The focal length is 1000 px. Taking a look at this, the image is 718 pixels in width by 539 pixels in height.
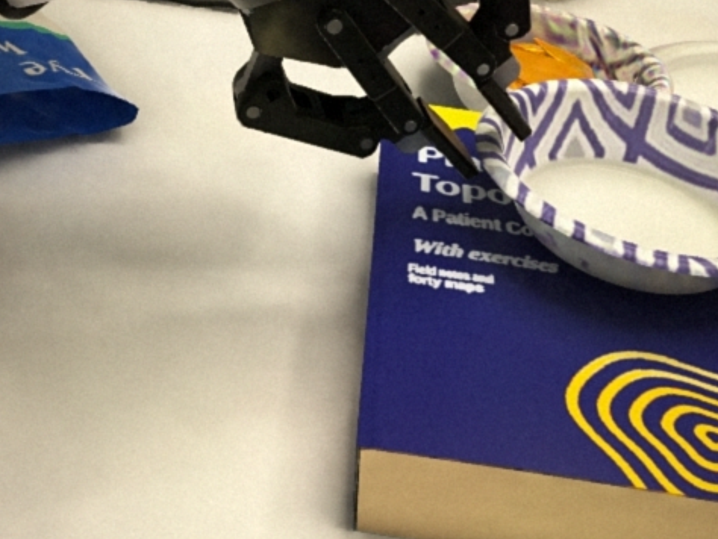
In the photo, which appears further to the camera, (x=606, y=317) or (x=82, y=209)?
(x=82, y=209)

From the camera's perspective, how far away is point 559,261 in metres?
0.428

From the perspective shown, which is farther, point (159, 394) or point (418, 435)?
point (159, 394)

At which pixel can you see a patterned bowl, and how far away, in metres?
(694, 188), 0.483 metres

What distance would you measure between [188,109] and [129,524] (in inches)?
11.25

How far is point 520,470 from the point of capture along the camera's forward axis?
332 millimetres

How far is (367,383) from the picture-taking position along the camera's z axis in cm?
35.2

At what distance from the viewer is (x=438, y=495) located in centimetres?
34.1

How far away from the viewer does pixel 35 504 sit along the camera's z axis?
1.118 ft

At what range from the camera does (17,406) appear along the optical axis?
0.373m

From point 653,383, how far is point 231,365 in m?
0.164

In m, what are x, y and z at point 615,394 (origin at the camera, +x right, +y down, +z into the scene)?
(0.092, 0.045, 0.366)

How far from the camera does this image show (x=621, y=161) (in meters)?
0.494

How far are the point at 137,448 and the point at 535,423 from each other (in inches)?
5.66

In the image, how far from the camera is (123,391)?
0.388m

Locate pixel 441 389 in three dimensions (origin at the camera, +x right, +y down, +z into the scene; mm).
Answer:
(29, 42, 354)

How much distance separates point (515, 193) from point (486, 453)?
114 millimetres

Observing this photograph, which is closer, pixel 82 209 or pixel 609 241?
pixel 609 241
